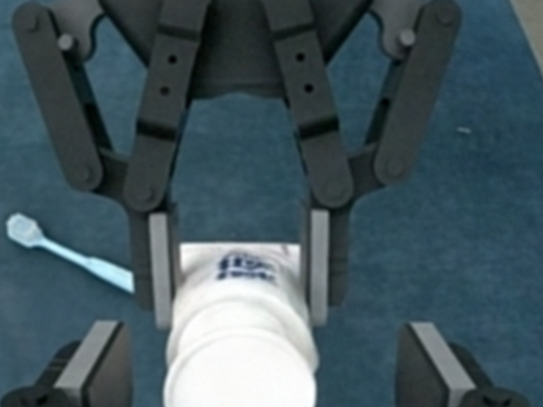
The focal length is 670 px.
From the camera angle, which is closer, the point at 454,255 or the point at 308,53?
the point at 308,53

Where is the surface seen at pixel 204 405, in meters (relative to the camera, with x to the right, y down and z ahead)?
(-0.013, 0.040, 0.129)

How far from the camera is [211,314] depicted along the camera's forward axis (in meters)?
0.14

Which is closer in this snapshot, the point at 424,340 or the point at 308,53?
the point at 424,340

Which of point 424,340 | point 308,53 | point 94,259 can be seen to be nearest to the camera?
point 424,340

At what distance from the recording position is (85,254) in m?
0.45

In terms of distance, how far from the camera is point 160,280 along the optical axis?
0.20 m

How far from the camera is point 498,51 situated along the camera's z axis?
0.58 m

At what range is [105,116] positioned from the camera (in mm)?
519

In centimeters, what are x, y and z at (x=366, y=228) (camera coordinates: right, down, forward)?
(6.7, 1.7, 46.4)

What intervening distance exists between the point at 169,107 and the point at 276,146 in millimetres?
321

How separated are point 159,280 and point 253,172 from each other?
0.29m

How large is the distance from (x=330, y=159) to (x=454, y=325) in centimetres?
26.6

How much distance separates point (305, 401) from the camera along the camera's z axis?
0.426 ft

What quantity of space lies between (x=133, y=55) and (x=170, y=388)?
0.47 m

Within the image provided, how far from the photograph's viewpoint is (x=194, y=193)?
478 mm

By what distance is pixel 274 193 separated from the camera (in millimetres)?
479
